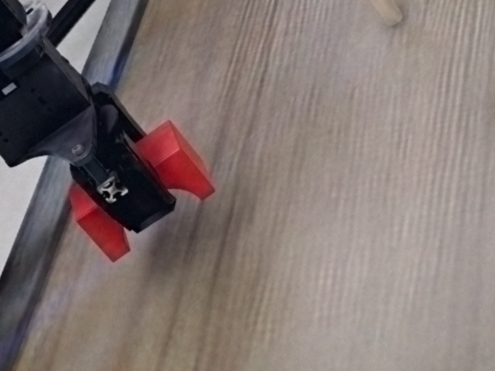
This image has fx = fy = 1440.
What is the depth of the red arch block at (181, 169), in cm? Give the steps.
Real size: about 4.1 cm
Endpoints: (153, 130), (202, 199)
Size in pixels = sqrt((202 - 153)^2 + (199 - 130)^2) = 85 px
Distance = focal length * real size / size in pixels = 1440 * 4.1 / 85 = 69.5 cm
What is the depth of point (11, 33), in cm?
61.5
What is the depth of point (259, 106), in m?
0.77
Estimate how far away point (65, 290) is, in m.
0.75
